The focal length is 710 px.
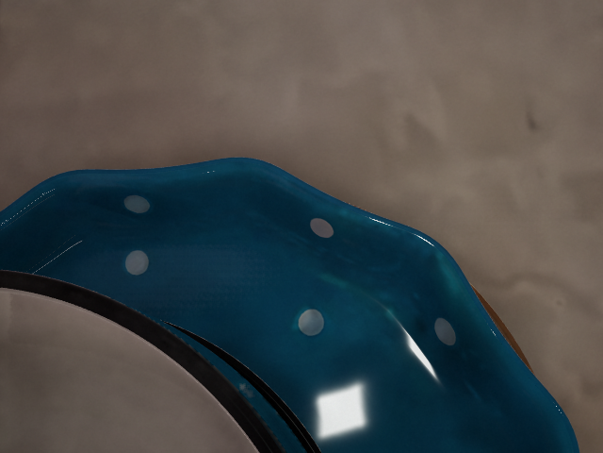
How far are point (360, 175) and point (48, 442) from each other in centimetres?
12.2

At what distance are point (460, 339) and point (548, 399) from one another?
2.4 centimetres

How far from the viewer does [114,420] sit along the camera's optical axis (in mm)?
141

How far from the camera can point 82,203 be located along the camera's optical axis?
19.2cm

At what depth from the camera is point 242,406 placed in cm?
9.0

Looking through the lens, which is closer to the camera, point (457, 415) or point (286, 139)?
point (457, 415)

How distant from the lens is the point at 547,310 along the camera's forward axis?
0.685ft

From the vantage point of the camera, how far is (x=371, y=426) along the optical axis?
0.592ft

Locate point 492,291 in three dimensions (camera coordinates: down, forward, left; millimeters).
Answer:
(19, 212, -57)

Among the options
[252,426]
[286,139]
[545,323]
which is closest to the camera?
[252,426]

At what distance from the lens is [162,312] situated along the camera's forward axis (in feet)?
0.634

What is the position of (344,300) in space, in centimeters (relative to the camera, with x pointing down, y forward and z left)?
(2.0, 18.9, -1.1)

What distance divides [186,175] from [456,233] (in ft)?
0.278

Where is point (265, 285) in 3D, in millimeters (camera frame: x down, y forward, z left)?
(16, 192, 10)

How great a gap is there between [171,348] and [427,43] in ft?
0.554

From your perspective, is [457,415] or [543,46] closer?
[457,415]

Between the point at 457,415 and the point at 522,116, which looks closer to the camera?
the point at 457,415

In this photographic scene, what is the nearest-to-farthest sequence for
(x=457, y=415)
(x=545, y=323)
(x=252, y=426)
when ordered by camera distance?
(x=252, y=426) < (x=457, y=415) < (x=545, y=323)

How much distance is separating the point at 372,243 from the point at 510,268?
0.184ft

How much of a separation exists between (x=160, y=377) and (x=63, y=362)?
0.020 m

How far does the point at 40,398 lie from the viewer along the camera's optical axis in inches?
5.55

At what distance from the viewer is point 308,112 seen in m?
0.231

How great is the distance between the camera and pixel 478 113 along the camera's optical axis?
22.5 cm
